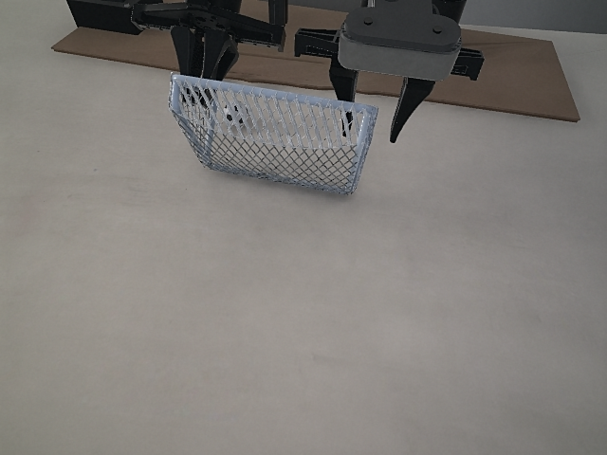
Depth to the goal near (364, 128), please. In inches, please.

13.0 in

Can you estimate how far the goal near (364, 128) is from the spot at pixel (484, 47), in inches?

21.0 in

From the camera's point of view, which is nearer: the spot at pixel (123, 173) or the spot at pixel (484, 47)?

the spot at pixel (123, 173)

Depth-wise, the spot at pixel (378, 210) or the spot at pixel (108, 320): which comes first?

the spot at pixel (108, 320)

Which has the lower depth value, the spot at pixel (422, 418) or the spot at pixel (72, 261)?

the spot at pixel (422, 418)

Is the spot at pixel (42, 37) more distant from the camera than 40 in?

no

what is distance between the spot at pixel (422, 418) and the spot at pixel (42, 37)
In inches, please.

33.5 in

